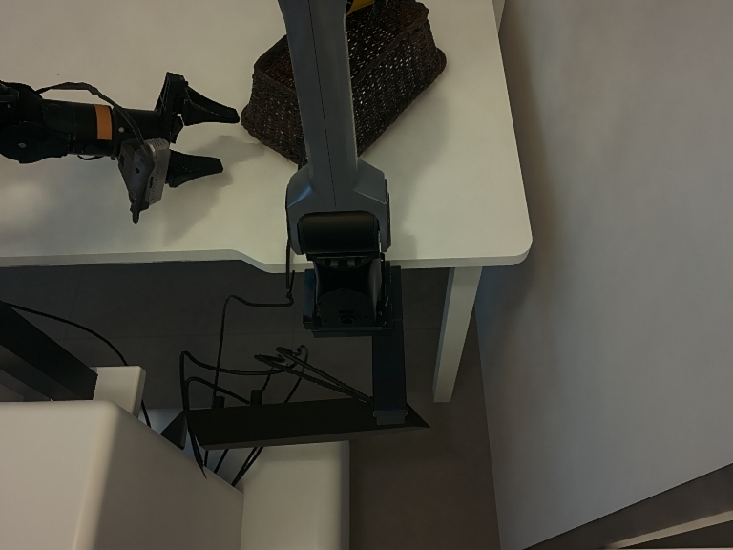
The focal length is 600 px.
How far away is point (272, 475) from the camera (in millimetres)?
1050

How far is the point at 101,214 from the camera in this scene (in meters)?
0.822

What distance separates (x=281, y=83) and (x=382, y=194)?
33.9cm

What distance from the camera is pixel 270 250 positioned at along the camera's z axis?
780mm

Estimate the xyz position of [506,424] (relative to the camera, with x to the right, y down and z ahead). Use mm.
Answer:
(278, 297, 1194)

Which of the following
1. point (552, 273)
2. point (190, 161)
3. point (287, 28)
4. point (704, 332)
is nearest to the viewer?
point (287, 28)

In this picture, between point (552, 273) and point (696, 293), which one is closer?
point (696, 293)

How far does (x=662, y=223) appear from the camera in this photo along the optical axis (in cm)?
52.5

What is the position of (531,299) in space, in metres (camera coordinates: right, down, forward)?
(0.269, 0.040, 0.981)

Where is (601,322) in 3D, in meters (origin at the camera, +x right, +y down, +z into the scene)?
(0.264, 0.053, 0.673)

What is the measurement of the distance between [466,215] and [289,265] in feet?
0.789

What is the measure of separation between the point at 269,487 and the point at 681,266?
31.09 inches

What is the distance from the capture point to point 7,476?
53.6 centimetres

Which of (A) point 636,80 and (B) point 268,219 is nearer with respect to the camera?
(A) point 636,80

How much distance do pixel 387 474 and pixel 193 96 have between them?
37.89 inches

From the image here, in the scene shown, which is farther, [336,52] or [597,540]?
[597,540]

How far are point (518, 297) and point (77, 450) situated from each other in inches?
29.76

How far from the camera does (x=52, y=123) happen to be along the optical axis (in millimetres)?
631

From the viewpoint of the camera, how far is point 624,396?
2.016 ft

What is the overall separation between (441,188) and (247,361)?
870 mm

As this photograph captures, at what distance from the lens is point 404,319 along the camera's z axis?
1.544 meters

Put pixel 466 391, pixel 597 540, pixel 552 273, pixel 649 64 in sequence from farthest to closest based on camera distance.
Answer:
pixel 466 391 → pixel 552 273 → pixel 597 540 → pixel 649 64

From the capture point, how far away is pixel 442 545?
4.211ft
